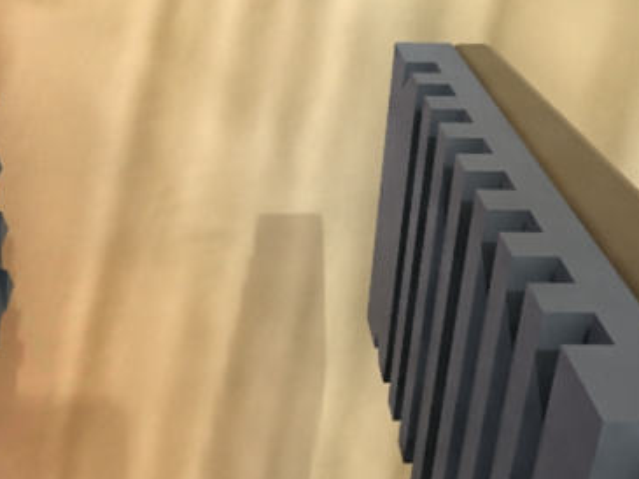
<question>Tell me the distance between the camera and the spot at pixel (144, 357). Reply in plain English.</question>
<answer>Along the camera's viewing axis, the spot at pixel (144, 357) is 109 mm out.</answer>
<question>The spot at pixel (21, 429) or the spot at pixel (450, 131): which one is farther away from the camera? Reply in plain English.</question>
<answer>Comparing how far the spot at pixel (21, 429) and the spot at pixel (450, 131) are from the camera, the farther is the spot at pixel (21, 429).</answer>
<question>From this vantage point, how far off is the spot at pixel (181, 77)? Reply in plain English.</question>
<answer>The camera's distance to the spot at pixel (181, 77) comes out to 102 mm.</answer>
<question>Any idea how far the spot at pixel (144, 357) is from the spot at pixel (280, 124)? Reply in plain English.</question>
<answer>The distance separating the spot at pixel (144, 357) and the spot at pixel (280, 124) is roughly 33 mm.</answer>
